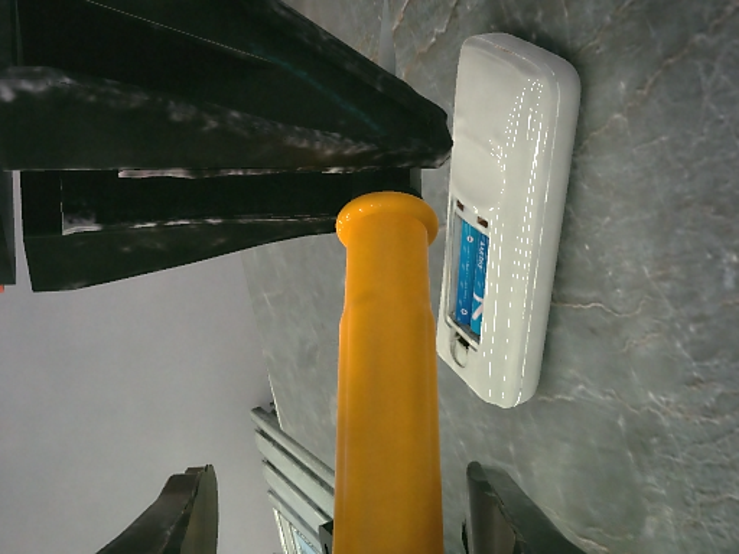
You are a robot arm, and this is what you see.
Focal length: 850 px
Q1. How far should the hand move laterally to line up with the spot at x=458, y=447?
A1. Right 0.049 m.

Q2. What's the approach-axis offset to the spot at x=725, y=358 from the fingertips?
A2. 0.073 m.

Q3. The spot at x=738, y=450: left or right of the hand?
A3. Right.

Q4. Left or right: which way must the jaws travel to line up with the spot at x=725, y=358?
A4. Right.

Q5. Along the line the hand is pointing, how far ahead of the fingertips does the spot at x=738, y=450 lie?
A5. 0.058 m.

Q6. Tell me how much farther the gripper must advance to line up with the spot at x=458, y=447.
A6. 0.155 m.

